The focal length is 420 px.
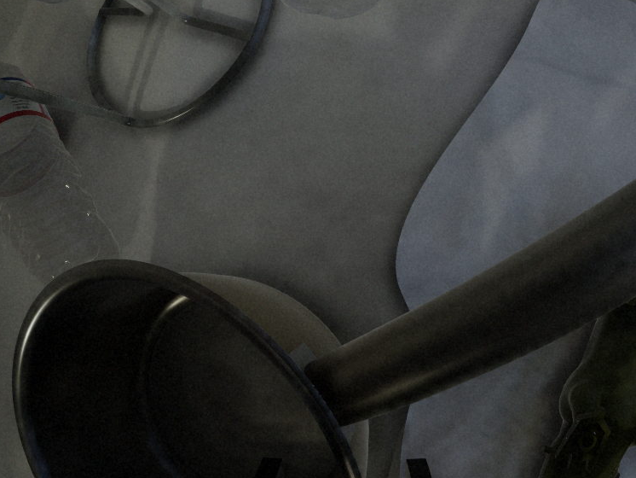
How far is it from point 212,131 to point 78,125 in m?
0.103

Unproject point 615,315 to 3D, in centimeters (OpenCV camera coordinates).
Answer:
(10.8, 2.7, 12.4)

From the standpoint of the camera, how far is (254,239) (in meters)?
0.194

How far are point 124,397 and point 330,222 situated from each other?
144mm

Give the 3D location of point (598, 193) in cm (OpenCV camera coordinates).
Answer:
(11.6, -2.1, 14.7)

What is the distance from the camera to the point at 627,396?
0.361 ft

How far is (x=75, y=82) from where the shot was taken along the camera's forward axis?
22.9 cm

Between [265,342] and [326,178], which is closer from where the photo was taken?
[265,342]

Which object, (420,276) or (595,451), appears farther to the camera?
(420,276)

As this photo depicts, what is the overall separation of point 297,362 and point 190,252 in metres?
0.111

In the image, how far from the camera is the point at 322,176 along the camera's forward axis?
7.26 inches

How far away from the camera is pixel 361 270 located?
18.0cm

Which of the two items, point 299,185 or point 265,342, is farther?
point 299,185

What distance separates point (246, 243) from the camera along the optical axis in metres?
0.195

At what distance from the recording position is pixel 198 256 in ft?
0.664

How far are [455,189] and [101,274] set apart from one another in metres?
0.137

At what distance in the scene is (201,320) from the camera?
196mm
